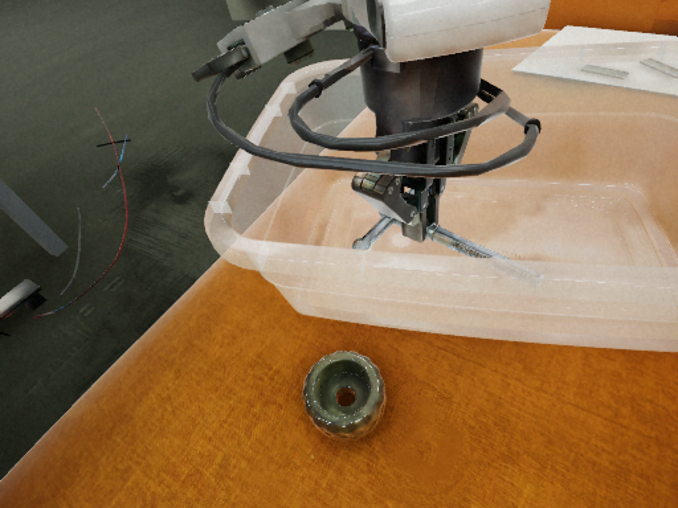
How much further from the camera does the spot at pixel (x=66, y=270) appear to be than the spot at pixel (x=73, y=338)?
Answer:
0.193 m
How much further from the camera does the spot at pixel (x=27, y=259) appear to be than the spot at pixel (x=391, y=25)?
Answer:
1.113 m
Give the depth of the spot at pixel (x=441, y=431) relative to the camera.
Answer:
0.277 m
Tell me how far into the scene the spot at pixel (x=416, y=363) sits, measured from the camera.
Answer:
0.313 m
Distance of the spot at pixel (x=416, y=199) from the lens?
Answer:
0.295 m
